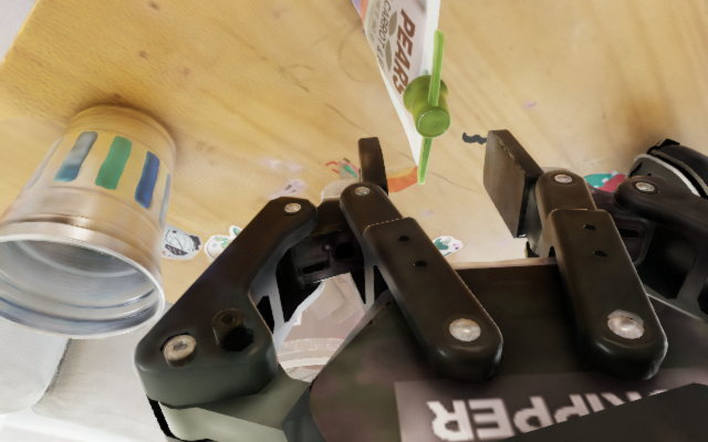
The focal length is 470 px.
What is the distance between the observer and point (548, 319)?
3.30 inches

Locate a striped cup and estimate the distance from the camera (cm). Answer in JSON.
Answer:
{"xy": [103, 240], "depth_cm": 22.5}

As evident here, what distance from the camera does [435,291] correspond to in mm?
81

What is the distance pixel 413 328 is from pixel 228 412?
0.03 meters

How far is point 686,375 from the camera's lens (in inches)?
2.86

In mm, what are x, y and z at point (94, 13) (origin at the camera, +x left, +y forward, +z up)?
(144, 258, 115)

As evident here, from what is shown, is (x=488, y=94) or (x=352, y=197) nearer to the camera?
(x=352, y=197)

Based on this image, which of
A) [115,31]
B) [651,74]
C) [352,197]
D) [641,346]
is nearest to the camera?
[641,346]

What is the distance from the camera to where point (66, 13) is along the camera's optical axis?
10.13 inches

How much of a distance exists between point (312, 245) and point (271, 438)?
0.166 feet

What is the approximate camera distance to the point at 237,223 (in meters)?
0.40

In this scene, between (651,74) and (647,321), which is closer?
(647,321)

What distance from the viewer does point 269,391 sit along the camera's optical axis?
81 mm

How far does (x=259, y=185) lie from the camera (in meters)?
0.36

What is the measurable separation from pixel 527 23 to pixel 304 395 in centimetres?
27.6

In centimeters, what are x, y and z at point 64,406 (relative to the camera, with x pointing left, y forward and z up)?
(68.6, 110.8, -44.0)

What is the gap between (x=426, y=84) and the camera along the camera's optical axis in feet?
0.58

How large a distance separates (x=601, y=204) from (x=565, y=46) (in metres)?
0.21
